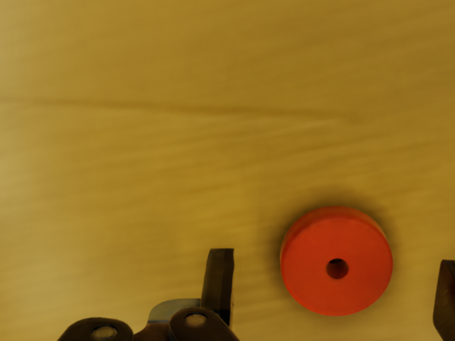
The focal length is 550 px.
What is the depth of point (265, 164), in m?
0.180
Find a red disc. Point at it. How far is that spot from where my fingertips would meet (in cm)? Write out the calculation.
Where the fingertips would meet: at (331, 276), depth ≈ 16.9 cm
Red disc: at (359, 268), depth ≈ 17.9 cm
Forward = object depth - fingertip depth = 17.9 - 16.9 = 1.0 cm
Right of the fingertips ≈ 1.1 cm
Down from the fingertips ≈ 0.0 cm
Straight-line distance = √(forward² + right² + down²) = √(1.0² + 1.1² + 0.0²) = 1.5 cm
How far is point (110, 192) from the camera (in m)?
0.183
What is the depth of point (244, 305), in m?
0.193
